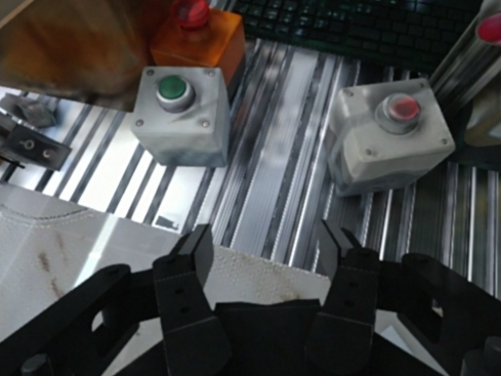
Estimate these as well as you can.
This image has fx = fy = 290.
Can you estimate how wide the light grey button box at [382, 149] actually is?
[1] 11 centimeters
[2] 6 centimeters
1
